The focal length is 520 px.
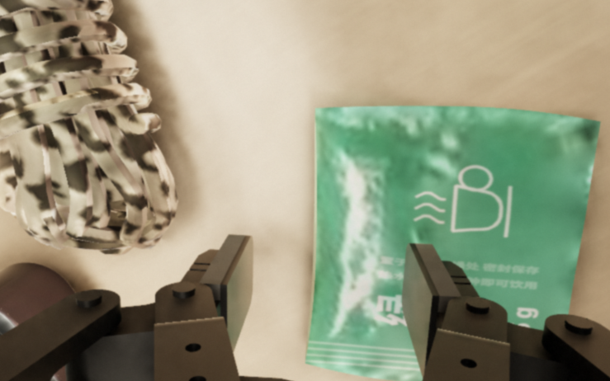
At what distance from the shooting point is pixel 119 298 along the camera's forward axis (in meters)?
0.109

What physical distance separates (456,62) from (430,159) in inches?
1.22

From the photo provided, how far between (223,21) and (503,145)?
0.096m

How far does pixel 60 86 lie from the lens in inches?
5.56

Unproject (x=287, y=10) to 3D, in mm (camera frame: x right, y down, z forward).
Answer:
(-5, -55, 160)

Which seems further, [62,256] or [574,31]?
[62,256]

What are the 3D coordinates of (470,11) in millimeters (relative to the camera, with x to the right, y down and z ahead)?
(50, -54, 158)

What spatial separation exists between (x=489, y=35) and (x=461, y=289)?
0.080m

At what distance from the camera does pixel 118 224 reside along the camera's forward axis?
0.174 m

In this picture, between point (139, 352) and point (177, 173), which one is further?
point (177, 173)

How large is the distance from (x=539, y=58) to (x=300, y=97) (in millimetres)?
74

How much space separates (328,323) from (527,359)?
0.283 feet

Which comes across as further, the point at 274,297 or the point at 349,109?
the point at 274,297

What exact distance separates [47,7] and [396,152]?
0.345 feet

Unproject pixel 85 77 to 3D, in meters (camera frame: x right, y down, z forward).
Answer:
(-0.057, -0.030, 0.136)

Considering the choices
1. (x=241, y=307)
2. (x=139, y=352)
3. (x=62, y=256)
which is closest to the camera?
(x=139, y=352)

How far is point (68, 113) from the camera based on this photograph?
0.134 meters

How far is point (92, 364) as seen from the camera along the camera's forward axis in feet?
0.344

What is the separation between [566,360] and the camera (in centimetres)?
9.8

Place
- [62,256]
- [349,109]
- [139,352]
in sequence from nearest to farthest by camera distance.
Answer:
[139,352] < [349,109] < [62,256]

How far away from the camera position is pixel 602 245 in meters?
0.175

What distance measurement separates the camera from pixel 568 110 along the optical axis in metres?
0.164

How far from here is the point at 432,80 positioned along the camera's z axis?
0.163m
